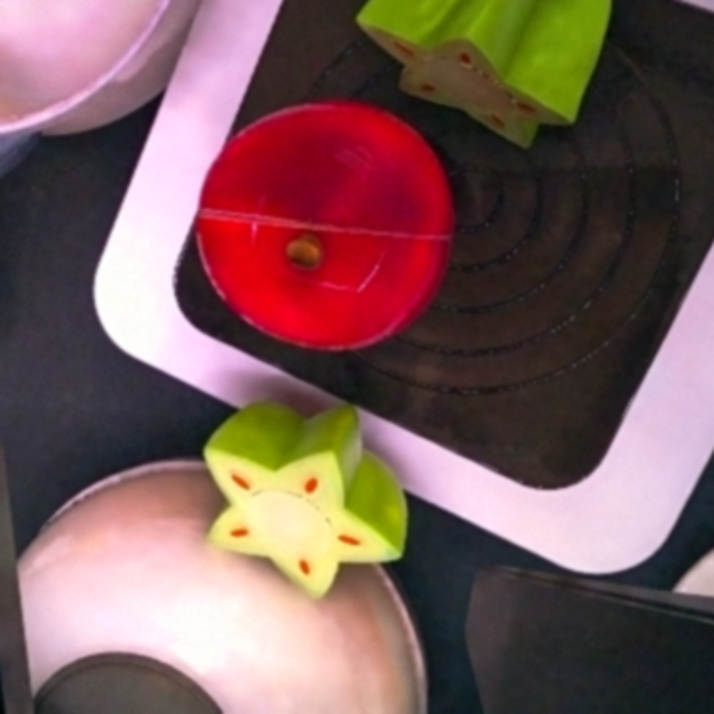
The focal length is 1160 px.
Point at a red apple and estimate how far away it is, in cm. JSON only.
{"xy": [304, 173], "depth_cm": 23.0}
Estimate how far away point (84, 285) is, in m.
0.341
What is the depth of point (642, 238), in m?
0.262
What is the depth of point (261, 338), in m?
0.291
